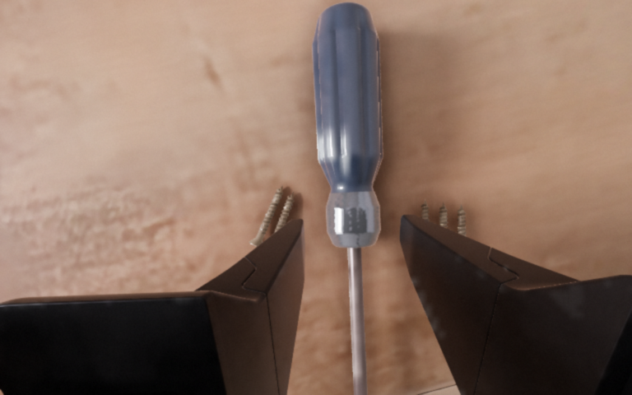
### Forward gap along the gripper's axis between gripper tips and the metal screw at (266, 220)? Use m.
0.028 meters

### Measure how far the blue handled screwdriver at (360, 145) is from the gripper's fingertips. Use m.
0.033 meters

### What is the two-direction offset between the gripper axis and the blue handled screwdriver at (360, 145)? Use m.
0.004 meters right, 0.026 meters up

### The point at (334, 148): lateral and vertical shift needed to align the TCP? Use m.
0.006 meters left, 0.025 meters up

